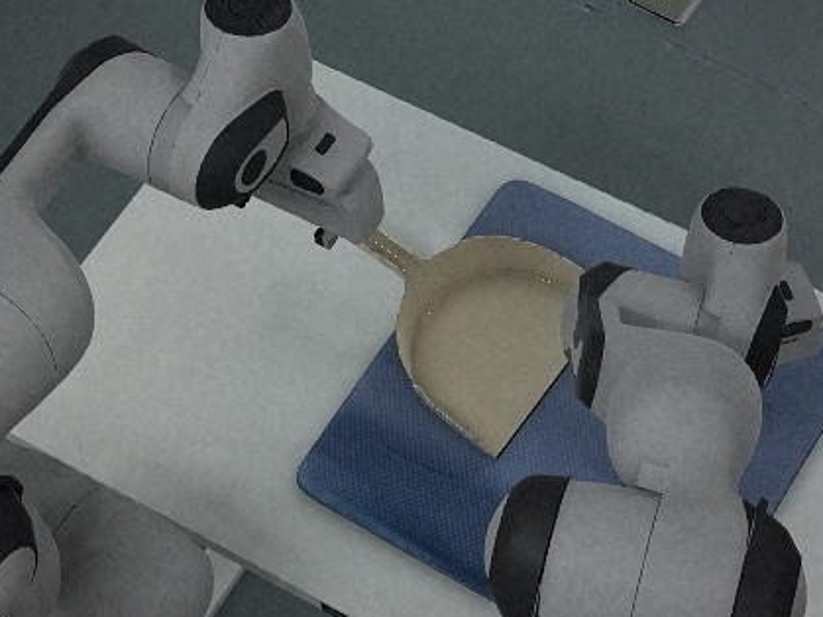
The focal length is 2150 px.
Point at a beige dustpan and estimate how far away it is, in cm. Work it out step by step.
Location: (501, 354)
Edge pixels: (407, 374), (509, 238)
Apparent size = sqrt((509 - 407)^2 + (374 - 238)^2) = 170 px
True size ≈ 17.8 cm
Depth = focal length * true size / apparent size = 2150 * 17.8 / 170 = 225.1 cm
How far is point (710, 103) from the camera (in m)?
3.28
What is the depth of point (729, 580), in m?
1.41
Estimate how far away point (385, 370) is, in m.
2.19
